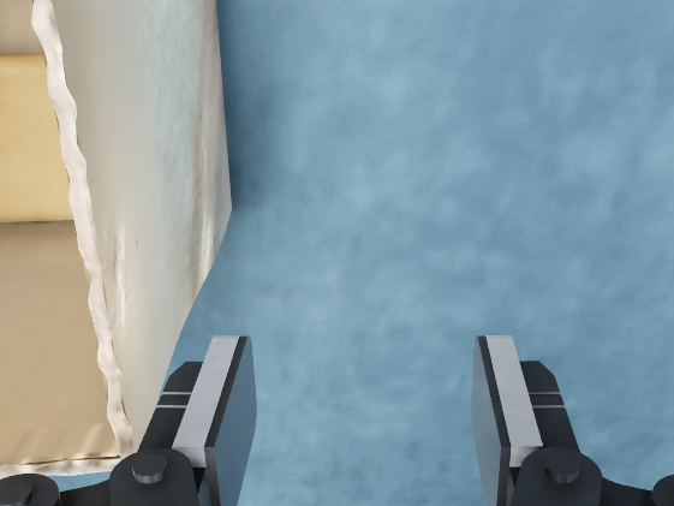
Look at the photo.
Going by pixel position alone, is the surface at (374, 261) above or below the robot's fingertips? Above.
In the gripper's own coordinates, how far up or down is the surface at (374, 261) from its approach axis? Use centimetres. 6 cm down.
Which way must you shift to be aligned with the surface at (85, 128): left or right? Left.
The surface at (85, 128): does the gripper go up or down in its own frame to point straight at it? Up.
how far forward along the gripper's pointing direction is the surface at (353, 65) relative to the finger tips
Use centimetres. 19 cm.
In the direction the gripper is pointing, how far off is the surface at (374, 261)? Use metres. 0.19 m.
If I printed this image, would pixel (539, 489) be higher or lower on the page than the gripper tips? Lower.
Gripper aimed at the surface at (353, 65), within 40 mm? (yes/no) Yes.
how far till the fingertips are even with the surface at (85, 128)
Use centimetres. 4 cm.
